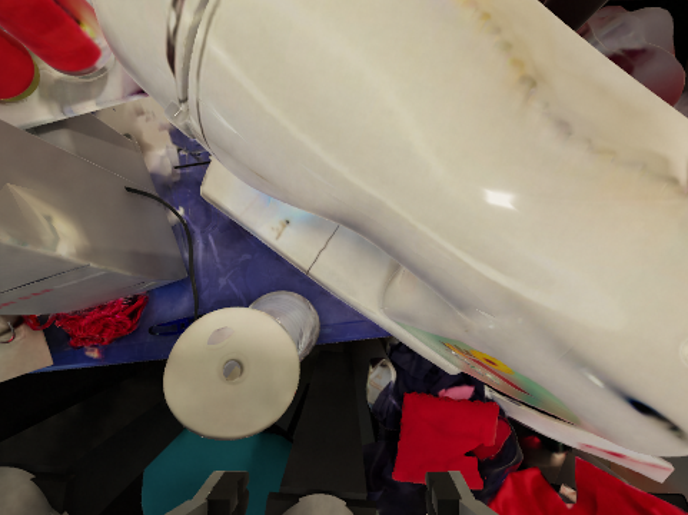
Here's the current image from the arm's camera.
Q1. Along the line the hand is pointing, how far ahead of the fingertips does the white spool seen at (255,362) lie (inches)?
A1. I'd say 4.7 inches.

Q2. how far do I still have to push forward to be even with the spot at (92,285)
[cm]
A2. Still 15.9 centimeters.

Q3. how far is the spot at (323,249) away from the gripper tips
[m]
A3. The spot at (323,249) is 0.239 meters away.

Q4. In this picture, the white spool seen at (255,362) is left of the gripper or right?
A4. My answer: left.

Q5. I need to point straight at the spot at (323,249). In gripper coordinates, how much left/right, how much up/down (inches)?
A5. Move the gripper 1.3 inches left and 5.1 inches up.

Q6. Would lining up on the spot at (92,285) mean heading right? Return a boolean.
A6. False

